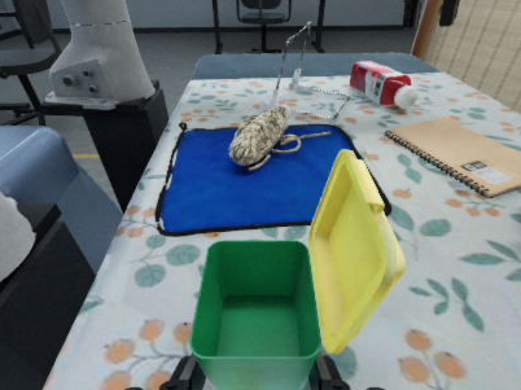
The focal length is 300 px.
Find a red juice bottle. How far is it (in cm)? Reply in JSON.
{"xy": [379, 82], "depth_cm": 62.4}
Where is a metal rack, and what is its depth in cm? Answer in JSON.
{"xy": [274, 101], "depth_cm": 60.3}
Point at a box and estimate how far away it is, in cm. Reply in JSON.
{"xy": [275, 346], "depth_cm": 21.4}
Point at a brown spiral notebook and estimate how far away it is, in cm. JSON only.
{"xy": [433, 136], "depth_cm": 51.4}
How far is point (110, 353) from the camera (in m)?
0.24
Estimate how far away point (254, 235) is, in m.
0.34
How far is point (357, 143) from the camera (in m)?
0.51
